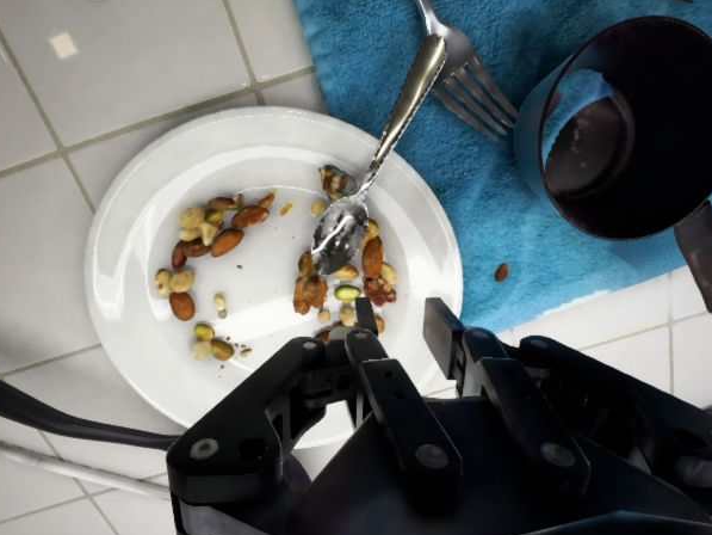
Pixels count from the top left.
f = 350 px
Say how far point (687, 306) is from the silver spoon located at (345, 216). 251 millimetres.
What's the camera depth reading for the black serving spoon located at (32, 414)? 196 millimetres.
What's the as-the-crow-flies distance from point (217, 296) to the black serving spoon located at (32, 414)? 121 millimetres.
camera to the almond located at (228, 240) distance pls 196 millimetres.
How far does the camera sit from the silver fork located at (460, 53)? 183 millimetres.
